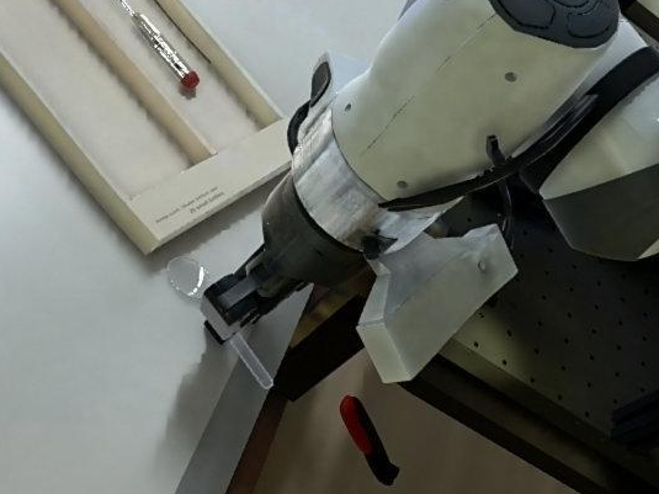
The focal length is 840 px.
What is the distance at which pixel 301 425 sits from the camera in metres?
1.453

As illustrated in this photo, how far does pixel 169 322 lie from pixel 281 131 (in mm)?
198

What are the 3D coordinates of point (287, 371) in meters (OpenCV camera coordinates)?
(-0.062, 0.187, 1.278)

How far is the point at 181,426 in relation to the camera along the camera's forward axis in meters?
0.564

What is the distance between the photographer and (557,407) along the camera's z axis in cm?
70.2

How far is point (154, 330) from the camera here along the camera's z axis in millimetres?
588

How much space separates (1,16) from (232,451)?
37.3 centimetres

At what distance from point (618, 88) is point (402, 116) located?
116 mm

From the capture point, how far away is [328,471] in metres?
1.435

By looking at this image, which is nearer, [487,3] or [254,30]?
[487,3]

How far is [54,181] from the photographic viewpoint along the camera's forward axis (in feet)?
1.991

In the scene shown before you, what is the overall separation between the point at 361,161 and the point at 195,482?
256mm

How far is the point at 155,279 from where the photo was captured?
608mm

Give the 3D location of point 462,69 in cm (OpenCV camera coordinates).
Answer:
(5.9, -7.8, 36.4)

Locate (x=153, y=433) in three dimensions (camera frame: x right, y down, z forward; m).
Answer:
(-0.113, 0.120, 0.552)

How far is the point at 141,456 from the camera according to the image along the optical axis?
0.541 m

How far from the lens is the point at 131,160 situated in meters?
0.645

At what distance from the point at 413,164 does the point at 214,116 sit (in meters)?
0.336

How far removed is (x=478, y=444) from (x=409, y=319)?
4.080ft
